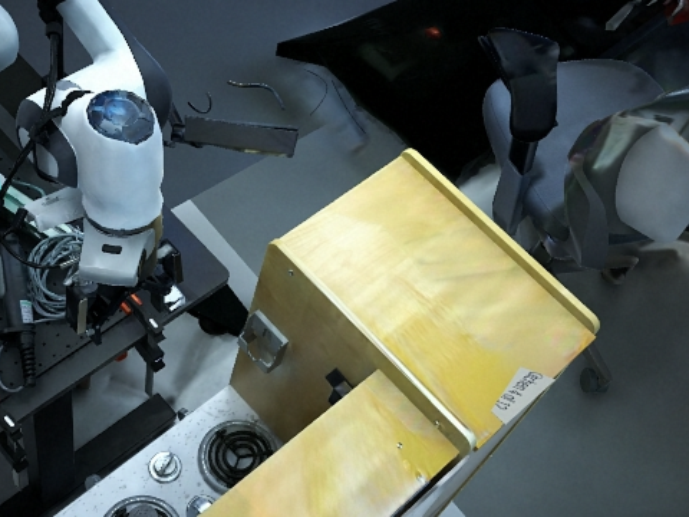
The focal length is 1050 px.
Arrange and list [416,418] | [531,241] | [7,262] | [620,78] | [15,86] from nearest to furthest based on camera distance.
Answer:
[416,418] < [7,262] < [15,86] < [620,78] < [531,241]

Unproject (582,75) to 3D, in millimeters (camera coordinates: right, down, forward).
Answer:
(537, -413, 2373)

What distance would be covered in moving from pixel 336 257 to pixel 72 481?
1019 millimetres

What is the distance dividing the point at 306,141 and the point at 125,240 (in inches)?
68.70

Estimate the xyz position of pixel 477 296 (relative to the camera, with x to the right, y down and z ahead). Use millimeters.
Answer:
(185, 53, 1465)

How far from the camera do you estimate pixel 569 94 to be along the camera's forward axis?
7.623 ft

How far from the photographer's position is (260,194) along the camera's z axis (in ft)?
8.92

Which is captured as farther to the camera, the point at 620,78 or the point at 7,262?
the point at 620,78

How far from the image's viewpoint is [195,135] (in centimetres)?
139.5

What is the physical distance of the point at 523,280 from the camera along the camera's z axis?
1.50m

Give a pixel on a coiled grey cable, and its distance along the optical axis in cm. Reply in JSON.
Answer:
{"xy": [36, 289], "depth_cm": 162.5}

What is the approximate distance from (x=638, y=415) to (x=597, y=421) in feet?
0.37

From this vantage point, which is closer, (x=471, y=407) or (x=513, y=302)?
(x=471, y=407)

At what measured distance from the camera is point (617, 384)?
264.2 centimetres

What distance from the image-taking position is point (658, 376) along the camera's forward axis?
2679 millimetres

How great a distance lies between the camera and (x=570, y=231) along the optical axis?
212.7 centimetres

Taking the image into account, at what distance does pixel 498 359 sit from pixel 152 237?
520 millimetres

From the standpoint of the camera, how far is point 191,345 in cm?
244.7
